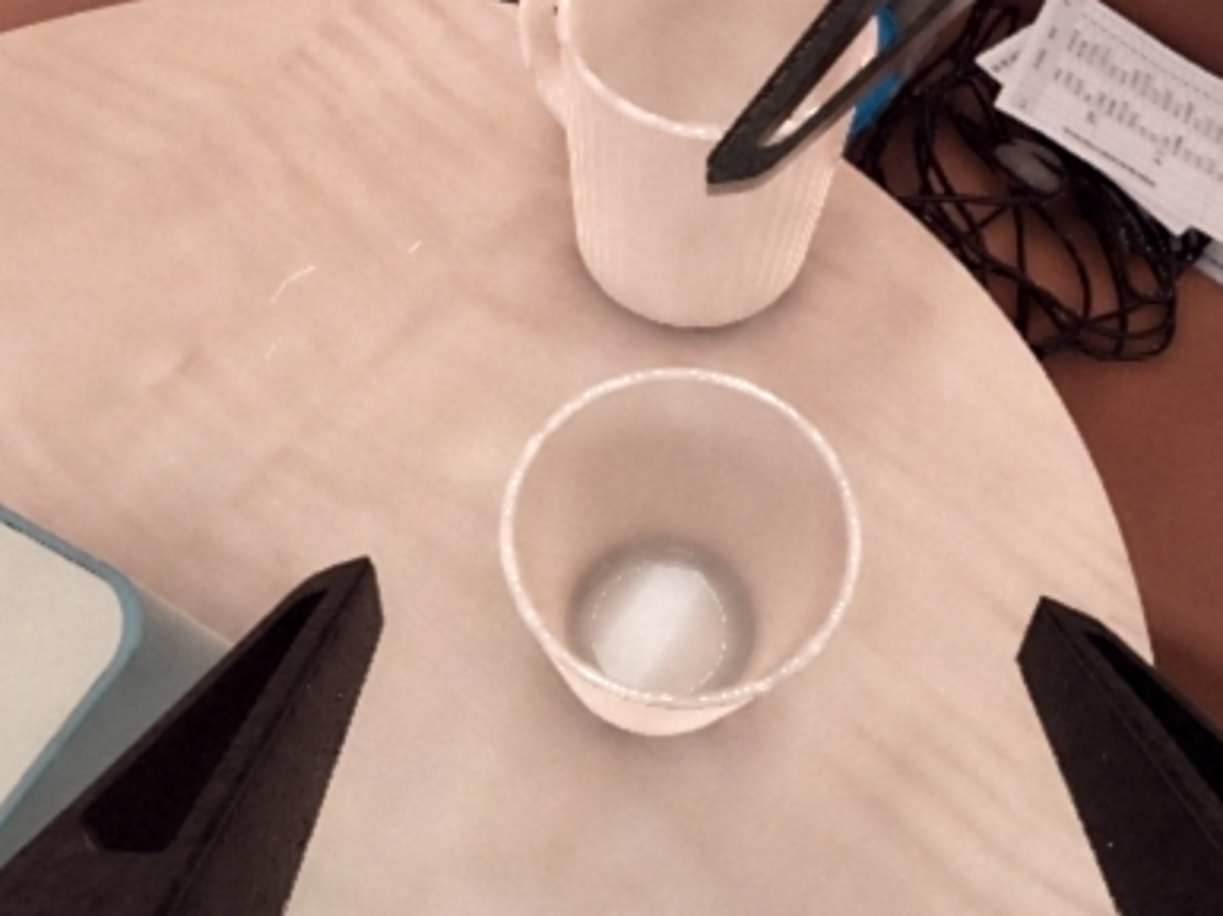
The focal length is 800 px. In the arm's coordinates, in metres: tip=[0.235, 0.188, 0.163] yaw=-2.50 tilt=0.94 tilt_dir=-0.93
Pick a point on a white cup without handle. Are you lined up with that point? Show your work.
White cup without handle: at (657, 584)
Going straight down, the gripper lands at: (663, 714)
Offset right in the image ≈ -0.003 m
Offset up in the image ≈ 0.041 m
Image right, in the arm's axes = (cos(yaw), sin(yaw)) = (cos(-2.50), sin(-2.50)) = (-0.801, -0.598)
Image up, in the arm's axes = (-sin(yaw), cos(yaw)) = (0.598, -0.801)
Move = offset right × image right + offset up × image up = -0.003 × (-0.801, -0.598) + 0.041 × (0.598, -0.801) = (0.027, -0.031) m
New position = tip + move = (0.235, 0.188) + (0.027, -0.031) = (0.262, 0.157) m
Length of the move = √(0.027² + (-0.031)²) = 0.041 m
Lined up (within 0.02 m)? 0.041 ≥ 0.02, so no
